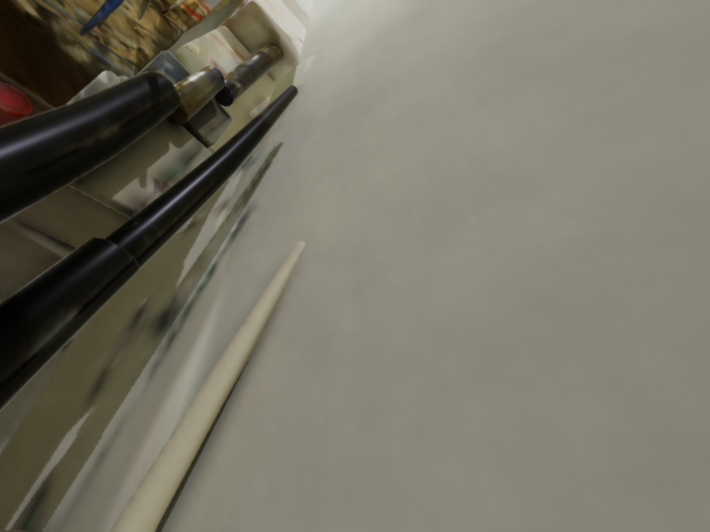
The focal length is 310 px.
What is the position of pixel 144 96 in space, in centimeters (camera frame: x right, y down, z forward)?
(-11.3, -8.8, 16.3)

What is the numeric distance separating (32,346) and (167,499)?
0.073 metres

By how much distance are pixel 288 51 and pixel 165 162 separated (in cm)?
22.3

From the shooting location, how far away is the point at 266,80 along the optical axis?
34.5 cm

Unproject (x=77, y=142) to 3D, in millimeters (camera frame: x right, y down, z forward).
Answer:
(-118, -51, 131)

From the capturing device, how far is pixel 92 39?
0.666ft

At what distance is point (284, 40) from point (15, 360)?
0.348 metres

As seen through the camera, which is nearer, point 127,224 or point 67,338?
point 67,338

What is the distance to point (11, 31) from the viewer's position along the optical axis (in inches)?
6.96

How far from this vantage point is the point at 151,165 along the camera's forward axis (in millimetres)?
183

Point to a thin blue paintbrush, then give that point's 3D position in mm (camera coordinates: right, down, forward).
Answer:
[98,18], at (-154, -146, 185)

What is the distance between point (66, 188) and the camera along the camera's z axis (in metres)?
0.161

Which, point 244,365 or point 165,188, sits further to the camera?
point 165,188

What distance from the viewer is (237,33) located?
0.313 meters

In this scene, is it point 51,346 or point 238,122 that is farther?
point 238,122

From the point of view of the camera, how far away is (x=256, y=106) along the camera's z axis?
31.0 centimetres

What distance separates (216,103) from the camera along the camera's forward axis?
24.7cm

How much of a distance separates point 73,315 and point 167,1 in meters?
0.294
